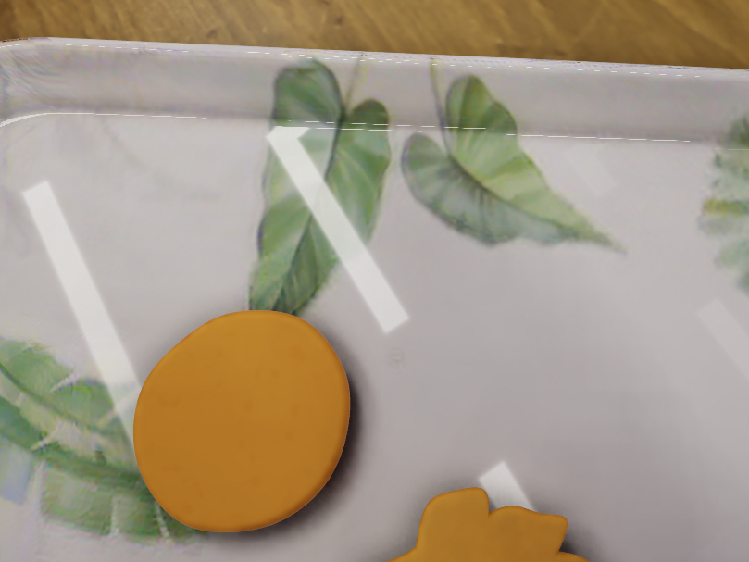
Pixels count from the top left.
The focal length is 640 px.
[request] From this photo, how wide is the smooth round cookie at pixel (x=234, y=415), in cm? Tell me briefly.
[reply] 4.3 cm, roughly.
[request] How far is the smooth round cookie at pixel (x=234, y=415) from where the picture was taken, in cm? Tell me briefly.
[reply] About 12.8 cm from the camera.
